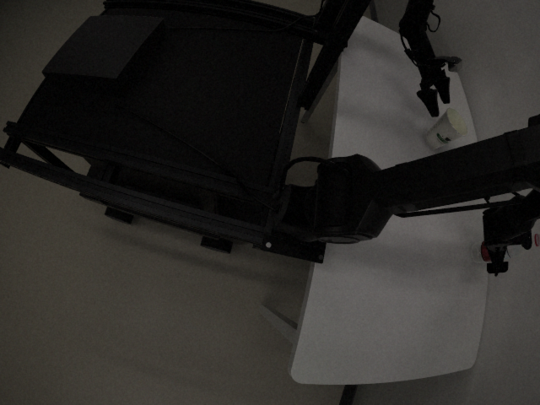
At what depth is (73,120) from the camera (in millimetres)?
429

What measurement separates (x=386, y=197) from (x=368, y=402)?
1.179 meters

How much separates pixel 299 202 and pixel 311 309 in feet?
0.731

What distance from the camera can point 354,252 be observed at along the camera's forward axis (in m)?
0.474

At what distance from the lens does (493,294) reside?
20.21 inches

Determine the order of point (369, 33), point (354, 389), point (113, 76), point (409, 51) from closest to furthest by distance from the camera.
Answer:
point (113, 76), point (409, 51), point (369, 33), point (354, 389)

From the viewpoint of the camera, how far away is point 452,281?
0.507 meters

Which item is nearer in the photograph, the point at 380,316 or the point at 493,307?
the point at 380,316

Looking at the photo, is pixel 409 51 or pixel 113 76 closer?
pixel 113 76

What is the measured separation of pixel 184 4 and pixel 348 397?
1.796m

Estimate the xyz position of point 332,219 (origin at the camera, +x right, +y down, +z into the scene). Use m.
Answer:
(0.068, 0.019, 0.266)

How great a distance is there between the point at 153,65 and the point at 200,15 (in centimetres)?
24.8

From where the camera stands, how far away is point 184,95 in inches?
19.50

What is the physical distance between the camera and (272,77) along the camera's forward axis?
555 millimetres

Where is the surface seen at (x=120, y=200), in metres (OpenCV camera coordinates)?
(-0.264, -0.004, 0.389)

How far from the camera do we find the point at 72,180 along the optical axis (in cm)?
38.1

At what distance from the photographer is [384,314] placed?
0.451 meters
